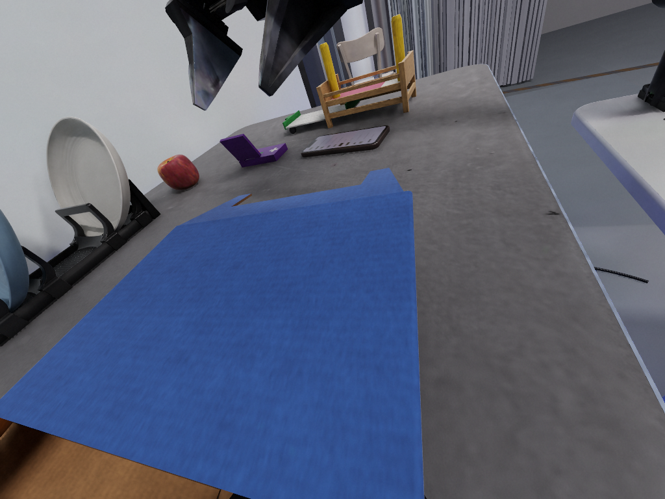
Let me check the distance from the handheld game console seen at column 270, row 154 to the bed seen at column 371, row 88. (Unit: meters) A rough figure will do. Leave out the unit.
0.26
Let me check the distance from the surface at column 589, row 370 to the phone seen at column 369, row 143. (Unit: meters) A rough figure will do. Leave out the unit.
0.37
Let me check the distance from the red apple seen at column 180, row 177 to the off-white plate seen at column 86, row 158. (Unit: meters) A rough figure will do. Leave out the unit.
0.14
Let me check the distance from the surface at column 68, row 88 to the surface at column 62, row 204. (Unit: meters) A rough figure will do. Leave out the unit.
0.25
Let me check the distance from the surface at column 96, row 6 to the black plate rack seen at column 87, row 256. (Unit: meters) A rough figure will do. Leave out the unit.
0.58
